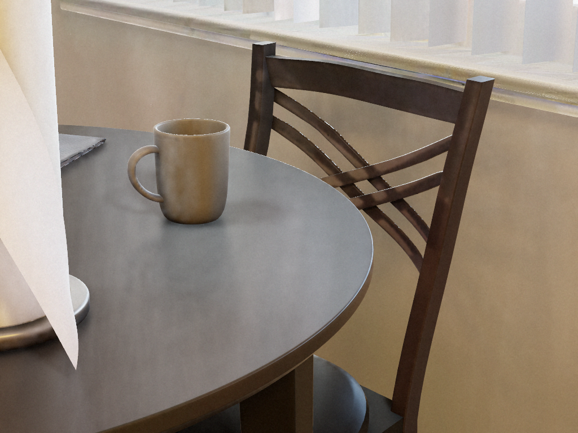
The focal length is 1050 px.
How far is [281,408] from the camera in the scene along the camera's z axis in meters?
1.025

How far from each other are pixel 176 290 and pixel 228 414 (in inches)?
15.58

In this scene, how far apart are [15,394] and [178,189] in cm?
41.4

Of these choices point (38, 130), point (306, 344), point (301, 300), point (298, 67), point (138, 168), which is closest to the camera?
point (38, 130)

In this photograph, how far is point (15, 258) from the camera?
80.7 centimetres

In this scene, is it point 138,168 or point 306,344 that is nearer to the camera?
point 306,344

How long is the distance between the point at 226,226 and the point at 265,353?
1.098 feet

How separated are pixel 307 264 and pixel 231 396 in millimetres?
277

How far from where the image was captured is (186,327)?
940mm

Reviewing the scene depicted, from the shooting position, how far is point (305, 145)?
1.640m

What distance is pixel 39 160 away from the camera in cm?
85.8

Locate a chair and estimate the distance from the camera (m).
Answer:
[343,394], 1.428 m

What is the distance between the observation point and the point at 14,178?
827 mm

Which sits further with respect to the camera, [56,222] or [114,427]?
[56,222]

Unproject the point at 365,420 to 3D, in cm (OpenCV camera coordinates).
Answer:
(10.1, 26.9, 138.5)

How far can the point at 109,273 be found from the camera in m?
1.063

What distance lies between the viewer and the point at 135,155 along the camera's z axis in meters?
1.176

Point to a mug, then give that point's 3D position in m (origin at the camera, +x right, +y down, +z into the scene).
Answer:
[188,146], at (-0.111, -0.078, 1.165)

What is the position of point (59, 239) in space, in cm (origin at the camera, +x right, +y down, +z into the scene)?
(-19.5, 2.0, 89.4)
